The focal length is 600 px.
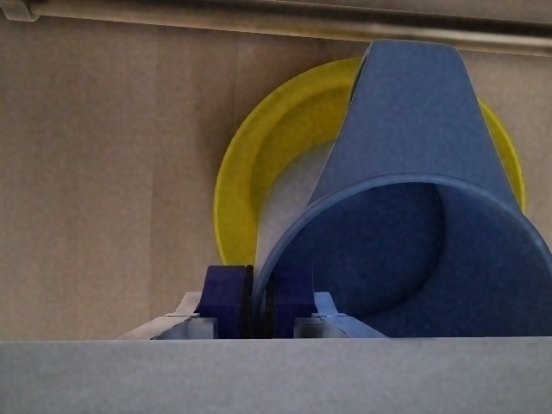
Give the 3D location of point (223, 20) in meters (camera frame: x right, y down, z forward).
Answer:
(-0.021, -0.075, 0.242)

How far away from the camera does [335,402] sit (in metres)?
0.085

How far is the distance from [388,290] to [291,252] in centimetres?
4.3

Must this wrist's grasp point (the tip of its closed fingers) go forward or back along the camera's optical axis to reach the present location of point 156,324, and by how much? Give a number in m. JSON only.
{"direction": "back", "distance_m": 0.045}

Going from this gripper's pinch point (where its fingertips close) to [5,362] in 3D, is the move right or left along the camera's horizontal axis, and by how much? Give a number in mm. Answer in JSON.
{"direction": "left", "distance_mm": 39}

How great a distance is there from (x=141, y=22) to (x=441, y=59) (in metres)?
0.138

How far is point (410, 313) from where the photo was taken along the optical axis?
0.238 m

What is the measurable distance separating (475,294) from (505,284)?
23mm

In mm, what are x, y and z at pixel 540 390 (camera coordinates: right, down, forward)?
(39, 27, 88)

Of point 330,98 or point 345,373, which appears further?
point 330,98

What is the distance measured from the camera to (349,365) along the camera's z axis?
0.313 ft

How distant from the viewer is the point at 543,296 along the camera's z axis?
15.7 cm

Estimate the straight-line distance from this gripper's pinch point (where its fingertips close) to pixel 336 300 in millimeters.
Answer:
80

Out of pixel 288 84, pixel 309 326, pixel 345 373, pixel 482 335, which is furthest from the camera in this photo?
pixel 288 84

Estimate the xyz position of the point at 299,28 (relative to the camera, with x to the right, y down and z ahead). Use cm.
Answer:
(1.0, -7.2, 24.3)

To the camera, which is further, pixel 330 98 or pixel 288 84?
pixel 330 98

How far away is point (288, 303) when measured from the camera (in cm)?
14.3

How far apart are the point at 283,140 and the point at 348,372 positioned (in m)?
0.179

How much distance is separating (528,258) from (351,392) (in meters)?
0.093

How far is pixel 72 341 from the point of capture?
0.348 ft

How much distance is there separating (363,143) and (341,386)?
0.243ft

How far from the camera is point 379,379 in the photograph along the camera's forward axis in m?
0.091

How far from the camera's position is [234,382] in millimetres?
90

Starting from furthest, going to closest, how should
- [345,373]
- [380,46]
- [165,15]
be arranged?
[165,15] → [380,46] → [345,373]

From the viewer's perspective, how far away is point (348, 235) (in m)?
0.245

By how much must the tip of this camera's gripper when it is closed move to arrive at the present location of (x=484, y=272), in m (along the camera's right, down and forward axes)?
(0.074, -0.004, 0.022)
